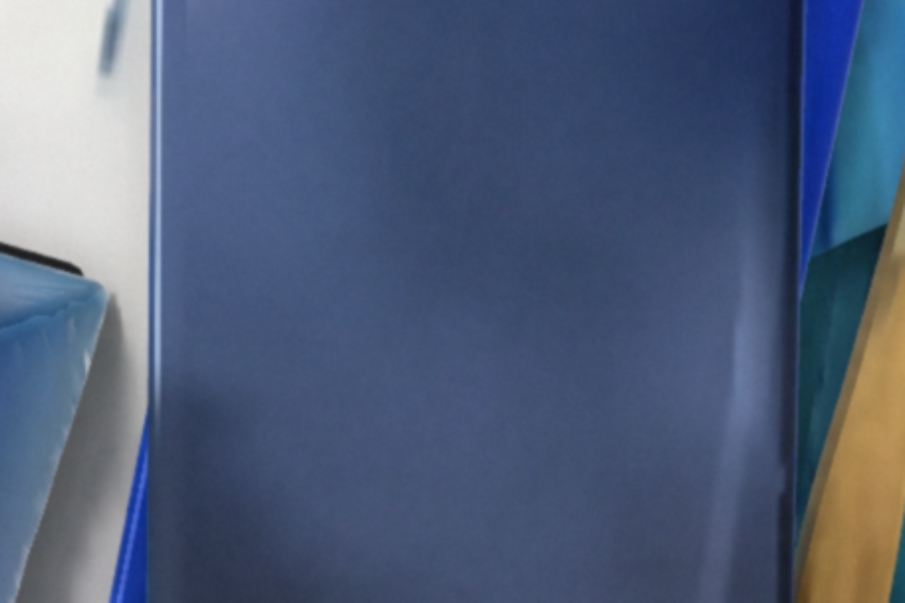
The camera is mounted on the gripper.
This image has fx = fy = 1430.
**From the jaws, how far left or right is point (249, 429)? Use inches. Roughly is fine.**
left by 1

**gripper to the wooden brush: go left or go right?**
right

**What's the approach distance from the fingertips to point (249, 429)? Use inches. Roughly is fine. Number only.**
1

